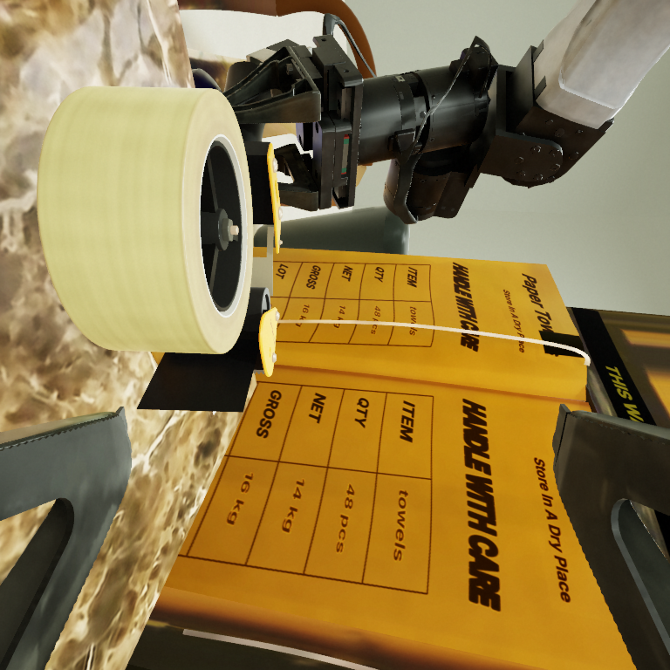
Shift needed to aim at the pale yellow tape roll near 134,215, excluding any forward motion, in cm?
6.5 centimeters left and 3.8 centimeters up.
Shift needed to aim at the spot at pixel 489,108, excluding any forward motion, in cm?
11.8 centimeters right and 10.3 centimeters up.
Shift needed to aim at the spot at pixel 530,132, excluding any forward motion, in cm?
13.7 centimeters right and 8.3 centimeters up.
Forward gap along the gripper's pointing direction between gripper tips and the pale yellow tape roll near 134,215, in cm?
Approx. 7.2 centimeters.
